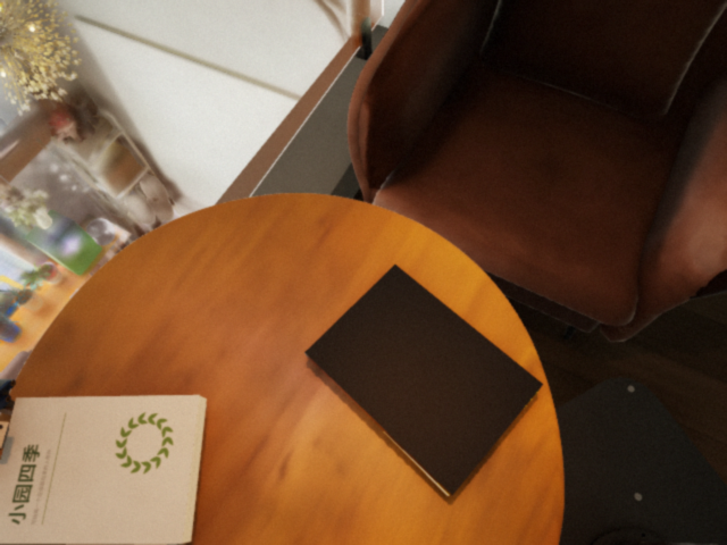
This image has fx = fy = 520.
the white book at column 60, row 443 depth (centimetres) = 58
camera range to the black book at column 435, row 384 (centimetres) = 61
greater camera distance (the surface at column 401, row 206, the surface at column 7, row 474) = surface at column 401, row 206
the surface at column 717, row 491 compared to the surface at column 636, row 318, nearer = surface at column 717, row 491
